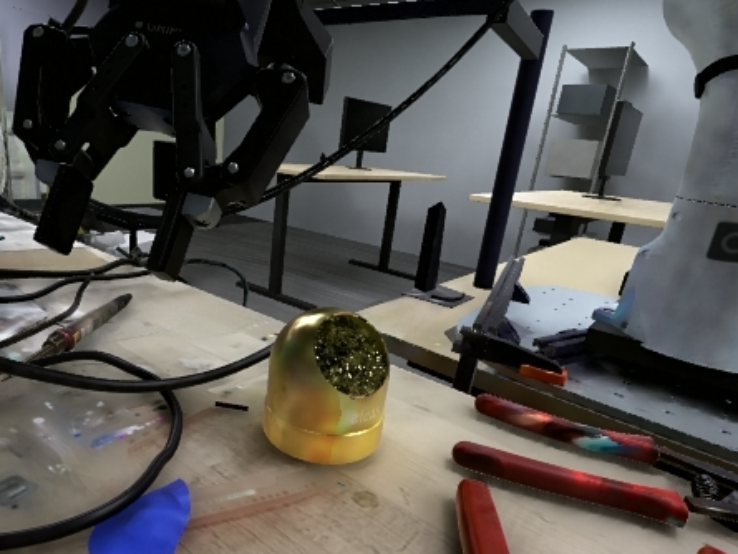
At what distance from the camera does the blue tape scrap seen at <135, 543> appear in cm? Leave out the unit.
17.6
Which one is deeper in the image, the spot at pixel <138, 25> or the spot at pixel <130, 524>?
spot at pixel <138, 25>
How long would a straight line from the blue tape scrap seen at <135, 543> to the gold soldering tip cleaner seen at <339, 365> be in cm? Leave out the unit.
12.3
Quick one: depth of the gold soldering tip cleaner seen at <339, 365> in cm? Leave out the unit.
25.6
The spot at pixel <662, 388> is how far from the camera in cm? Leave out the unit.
54.7
